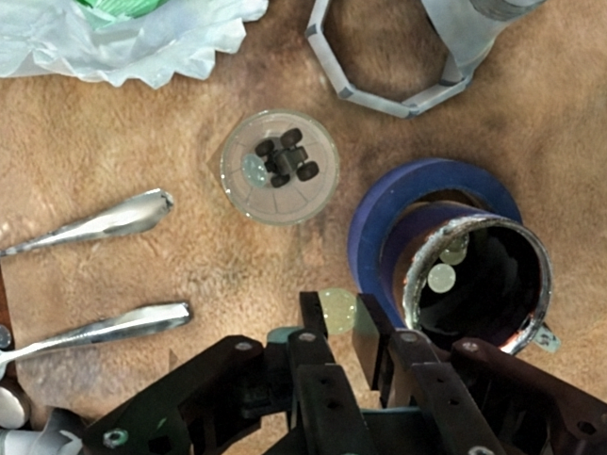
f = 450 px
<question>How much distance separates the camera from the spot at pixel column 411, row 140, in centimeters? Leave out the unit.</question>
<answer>25.5</answer>
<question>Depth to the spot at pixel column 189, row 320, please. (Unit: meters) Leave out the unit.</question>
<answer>0.260</answer>
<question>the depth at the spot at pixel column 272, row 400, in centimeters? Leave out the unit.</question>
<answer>11.8</answer>
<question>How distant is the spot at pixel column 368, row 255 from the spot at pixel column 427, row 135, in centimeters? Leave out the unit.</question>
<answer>8.1</answer>
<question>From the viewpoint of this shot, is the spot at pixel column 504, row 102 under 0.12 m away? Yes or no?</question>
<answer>No</answer>
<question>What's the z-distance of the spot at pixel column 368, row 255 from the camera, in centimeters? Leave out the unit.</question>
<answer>24.1</answer>
